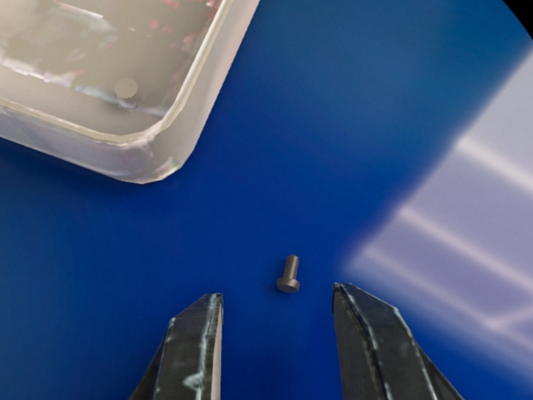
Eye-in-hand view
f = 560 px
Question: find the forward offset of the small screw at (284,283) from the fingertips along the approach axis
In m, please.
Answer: 0.010 meters

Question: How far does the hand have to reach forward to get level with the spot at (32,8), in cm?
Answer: 6.6 centimeters

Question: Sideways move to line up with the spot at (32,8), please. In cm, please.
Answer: left by 6.6 centimeters

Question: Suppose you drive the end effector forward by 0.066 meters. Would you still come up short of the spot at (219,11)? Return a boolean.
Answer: false

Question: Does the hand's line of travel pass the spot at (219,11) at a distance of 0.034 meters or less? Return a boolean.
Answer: false

